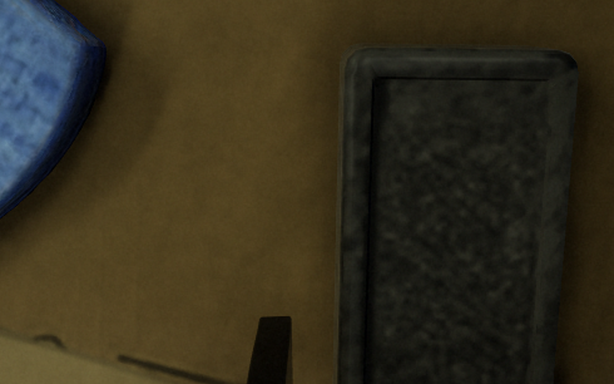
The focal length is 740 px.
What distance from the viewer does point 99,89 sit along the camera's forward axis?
18.6 cm

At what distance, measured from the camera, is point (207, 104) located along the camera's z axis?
7.38 inches

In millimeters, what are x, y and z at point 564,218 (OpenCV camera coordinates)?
(57, 6, 161)

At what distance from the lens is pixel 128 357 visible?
0.20 meters

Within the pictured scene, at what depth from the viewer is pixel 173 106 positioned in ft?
0.61

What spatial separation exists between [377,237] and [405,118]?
2.7cm

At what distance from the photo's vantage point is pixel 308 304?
0.20m

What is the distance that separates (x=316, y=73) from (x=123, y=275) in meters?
0.07

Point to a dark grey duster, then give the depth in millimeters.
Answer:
(481, 220), 162 millimeters

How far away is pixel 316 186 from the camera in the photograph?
0.627ft

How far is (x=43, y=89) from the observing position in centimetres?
16.7

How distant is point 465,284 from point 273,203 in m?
0.06

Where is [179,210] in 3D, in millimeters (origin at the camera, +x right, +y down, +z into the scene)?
(-32, 5, 192)

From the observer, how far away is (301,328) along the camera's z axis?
0.20m
